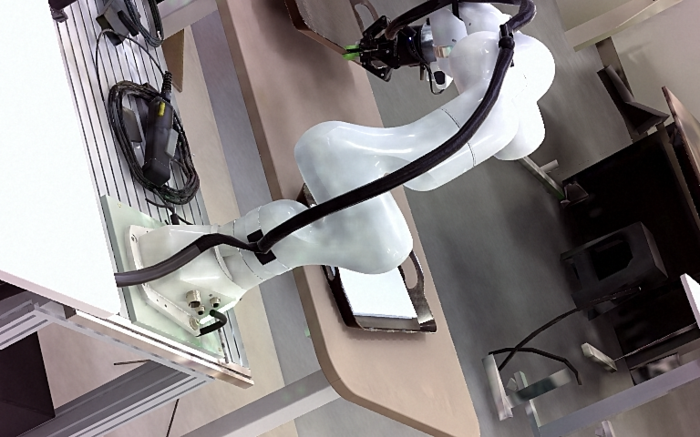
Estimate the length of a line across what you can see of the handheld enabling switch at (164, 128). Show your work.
Actual span ~ 4.7 cm
Opposite edges: (146, 127), (174, 129)
Span in pixels = sqrt((174 - 146)**2 + (129 - 127)**2) = 28 px
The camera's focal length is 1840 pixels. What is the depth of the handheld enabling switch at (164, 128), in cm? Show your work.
Distance = focal length * actual span / span in pixels = 1840 * 4.7 / 28 = 308.9 cm
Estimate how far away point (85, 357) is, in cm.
424.7
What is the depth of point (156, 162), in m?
3.07
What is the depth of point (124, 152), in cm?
306.6
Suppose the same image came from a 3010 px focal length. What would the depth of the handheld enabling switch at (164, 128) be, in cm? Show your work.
Distance = focal length * actual span / span in pixels = 3010 * 4.7 / 28 = 505.2 cm
